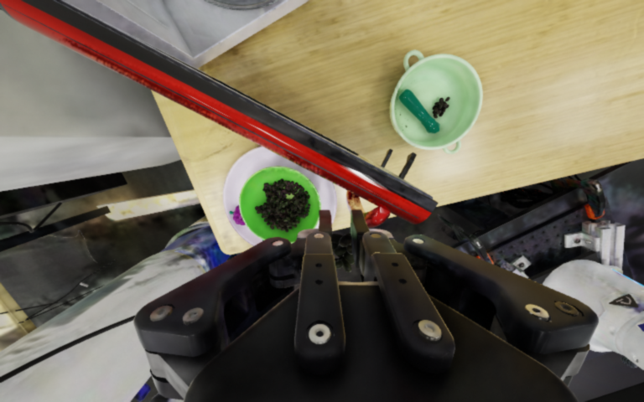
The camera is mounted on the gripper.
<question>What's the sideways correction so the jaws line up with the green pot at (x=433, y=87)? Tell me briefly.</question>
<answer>20.1 centimetres right, more or less.</answer>
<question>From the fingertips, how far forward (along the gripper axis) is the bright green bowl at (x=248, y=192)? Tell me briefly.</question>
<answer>Still 29.6 centimetres.</answer>
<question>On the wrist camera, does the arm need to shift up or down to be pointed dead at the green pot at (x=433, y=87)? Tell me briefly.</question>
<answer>Move the hand up.</answer>
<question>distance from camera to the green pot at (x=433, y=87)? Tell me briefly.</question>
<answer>Somewhere near 43.7 centimetres.</answer>
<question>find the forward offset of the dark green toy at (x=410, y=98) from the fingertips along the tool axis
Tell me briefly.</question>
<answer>Roughly 31.5 centimetres.</answer>
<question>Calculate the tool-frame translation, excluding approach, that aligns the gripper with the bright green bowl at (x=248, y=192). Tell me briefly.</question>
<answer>Move 15.9 centimetres left and 6.0 centimetres down.</answer>
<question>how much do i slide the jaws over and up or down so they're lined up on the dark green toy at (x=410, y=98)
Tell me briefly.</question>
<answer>Jog 15.1 centimetres right and 11.5 centimetres up.</answer>
